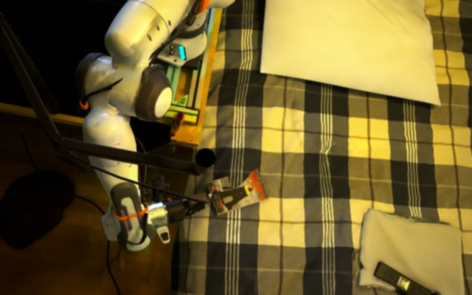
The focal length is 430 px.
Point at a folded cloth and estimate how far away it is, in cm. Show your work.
Position in the image: (433, 243)
Endpoints: (360, 248), (461, 255)
Size in the image = √((461 − 360)² + (255 − 248)²) = 101 px
Actual size ≈ 32.3 cm
Depth = focal length × actual size / size in the image = 430 × 32.3 / 101 = 137.5 cm
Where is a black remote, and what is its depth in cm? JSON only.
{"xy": [412, 287], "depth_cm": 136.3}
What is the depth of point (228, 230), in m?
1.317
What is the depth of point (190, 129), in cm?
131.0
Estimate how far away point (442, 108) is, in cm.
157.5
